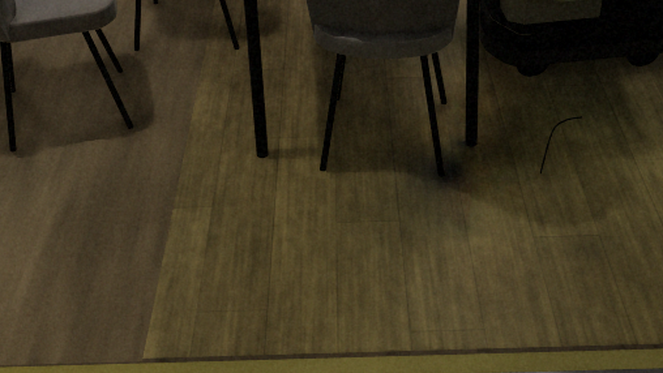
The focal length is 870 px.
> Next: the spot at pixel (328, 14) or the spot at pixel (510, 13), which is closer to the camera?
The spot at pixel (328, 14) is nearer.
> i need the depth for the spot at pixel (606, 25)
About 3.06 m from the camera.
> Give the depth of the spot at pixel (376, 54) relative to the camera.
It's roughly 2.51 m from the lens.
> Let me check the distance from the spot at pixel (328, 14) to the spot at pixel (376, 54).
0.18 m
